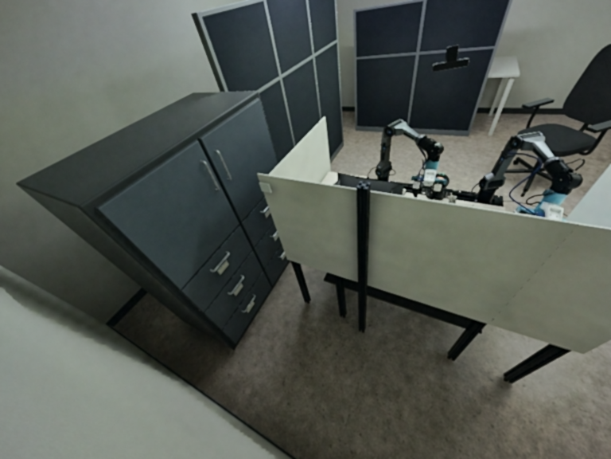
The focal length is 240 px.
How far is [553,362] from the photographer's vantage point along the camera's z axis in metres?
1.451

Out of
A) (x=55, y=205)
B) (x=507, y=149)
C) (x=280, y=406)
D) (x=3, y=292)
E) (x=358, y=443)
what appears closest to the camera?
(x=3, y=292)

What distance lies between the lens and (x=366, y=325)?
1.779 m

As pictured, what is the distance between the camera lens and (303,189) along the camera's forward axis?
1.043m

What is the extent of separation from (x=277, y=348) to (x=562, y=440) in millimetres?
1618

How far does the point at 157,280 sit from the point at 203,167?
1.923ft

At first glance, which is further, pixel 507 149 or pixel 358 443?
pixel 358 443

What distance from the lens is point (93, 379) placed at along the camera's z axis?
0.544m

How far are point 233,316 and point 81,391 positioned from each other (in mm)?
1274

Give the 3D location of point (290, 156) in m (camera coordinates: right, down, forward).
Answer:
(-0.081, -0.399, 1.320)

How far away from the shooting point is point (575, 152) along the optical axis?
2060 millimetres

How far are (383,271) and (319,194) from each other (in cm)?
51.1

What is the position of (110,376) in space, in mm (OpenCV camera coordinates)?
(-526, 396, 650)

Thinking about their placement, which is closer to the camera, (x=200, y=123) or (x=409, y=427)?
(x=200, y=123)

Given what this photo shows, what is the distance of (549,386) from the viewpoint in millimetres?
1378

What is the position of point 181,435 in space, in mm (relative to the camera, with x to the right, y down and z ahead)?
(-284, 471, 553)

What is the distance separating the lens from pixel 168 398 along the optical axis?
2.706 feet

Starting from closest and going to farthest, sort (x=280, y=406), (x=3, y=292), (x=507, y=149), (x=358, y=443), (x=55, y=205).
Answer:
(x=3, y=292)
(x=55, y=205)
(x=507, y=149)
(x=358, y=443)
(x=280, y=406)

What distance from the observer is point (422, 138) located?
1.187 metres

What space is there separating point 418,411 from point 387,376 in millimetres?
226

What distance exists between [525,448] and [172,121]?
98.14 inches

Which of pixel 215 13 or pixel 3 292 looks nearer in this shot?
pixel 3 292

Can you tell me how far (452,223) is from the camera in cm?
82.8
